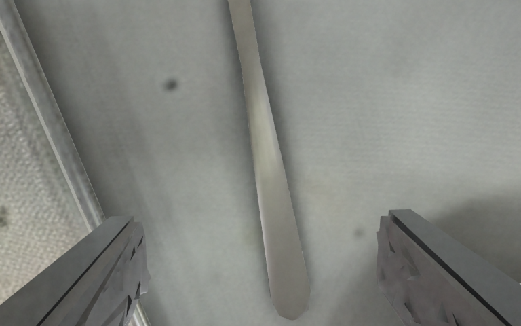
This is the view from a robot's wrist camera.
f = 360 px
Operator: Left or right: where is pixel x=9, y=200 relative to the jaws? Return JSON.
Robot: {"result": "left"}
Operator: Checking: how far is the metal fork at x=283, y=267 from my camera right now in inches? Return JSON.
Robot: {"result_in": 5}
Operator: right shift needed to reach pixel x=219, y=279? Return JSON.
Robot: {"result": false}
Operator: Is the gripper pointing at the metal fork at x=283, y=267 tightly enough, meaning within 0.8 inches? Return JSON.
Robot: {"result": false}
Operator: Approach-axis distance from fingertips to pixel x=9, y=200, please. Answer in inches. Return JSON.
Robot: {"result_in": 2}
